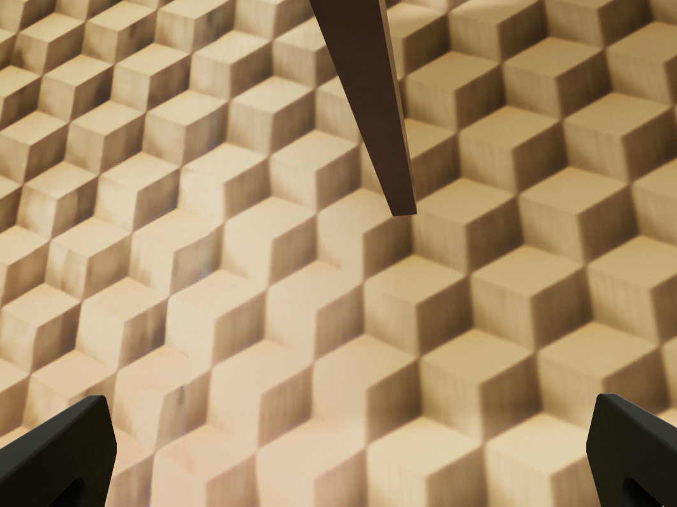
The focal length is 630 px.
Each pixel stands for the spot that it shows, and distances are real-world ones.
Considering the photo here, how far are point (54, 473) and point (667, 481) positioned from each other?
0.090 metres

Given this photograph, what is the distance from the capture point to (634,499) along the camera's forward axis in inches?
4.10

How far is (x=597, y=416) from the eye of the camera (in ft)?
0.375

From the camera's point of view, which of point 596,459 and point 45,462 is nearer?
point 45,462

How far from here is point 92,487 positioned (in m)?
0.108

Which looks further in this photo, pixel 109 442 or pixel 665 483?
pixel 109 442

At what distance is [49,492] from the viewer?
0.093m

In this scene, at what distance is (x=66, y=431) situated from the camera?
0.098 metres

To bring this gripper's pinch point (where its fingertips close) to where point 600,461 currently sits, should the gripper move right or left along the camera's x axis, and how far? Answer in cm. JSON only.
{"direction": "right", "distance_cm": 4.5}

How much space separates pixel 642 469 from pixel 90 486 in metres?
0.090

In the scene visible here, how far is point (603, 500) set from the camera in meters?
0.112

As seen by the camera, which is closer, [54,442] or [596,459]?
[54,442]

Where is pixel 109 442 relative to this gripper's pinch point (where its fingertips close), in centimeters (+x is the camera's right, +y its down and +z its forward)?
(-4.5, 0.4, -0.1)

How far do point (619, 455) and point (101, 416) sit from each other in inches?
3.54

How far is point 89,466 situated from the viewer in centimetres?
10.7

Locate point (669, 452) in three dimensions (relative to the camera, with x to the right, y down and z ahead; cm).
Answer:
(4.7, 2.8, 9.0)

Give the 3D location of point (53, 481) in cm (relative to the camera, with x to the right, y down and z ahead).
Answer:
(-4.3, 3.5, 9.4)

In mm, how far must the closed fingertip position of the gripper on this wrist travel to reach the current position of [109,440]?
45

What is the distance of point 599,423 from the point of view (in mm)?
113

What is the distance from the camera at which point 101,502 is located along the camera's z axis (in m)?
0.112

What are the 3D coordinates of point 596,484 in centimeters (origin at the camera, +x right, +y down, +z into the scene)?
(4.7, 4.2, 11.5)

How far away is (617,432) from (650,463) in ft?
0.036
